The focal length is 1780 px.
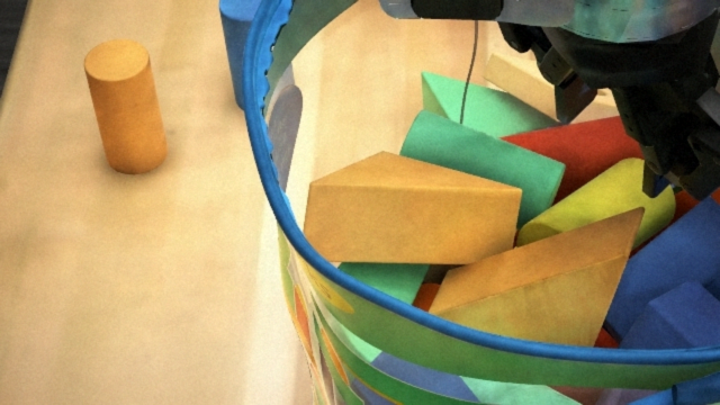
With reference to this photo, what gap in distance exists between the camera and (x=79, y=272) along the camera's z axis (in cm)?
101.6

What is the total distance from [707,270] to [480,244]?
0.103 meters

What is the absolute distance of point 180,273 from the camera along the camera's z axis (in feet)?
3.313

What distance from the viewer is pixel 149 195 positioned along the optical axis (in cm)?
105.8

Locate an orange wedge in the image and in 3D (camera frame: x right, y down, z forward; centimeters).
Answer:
(416, 219), at (2.6, 0.8, 80.4)

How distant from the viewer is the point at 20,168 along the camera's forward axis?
3.556ft

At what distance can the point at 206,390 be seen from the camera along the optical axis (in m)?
0.947

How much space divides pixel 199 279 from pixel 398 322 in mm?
398

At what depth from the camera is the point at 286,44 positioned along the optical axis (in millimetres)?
737

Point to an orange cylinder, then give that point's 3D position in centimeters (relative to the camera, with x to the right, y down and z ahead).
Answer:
(129,145), at (-13.6, -3.4, 105.4)

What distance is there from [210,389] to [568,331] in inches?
9.66

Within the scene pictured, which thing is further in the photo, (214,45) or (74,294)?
(214,45)

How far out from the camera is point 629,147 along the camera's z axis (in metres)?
0.865

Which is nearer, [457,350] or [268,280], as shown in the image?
[457,350]

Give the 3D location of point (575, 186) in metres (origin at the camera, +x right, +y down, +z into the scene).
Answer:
(0.105, -0.008, 0.871)

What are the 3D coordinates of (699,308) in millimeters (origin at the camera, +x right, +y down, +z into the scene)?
(148, 46, 777)

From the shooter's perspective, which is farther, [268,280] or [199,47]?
[199,47]

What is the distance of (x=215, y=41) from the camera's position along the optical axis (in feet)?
3.798

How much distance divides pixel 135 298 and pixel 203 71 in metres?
0.196
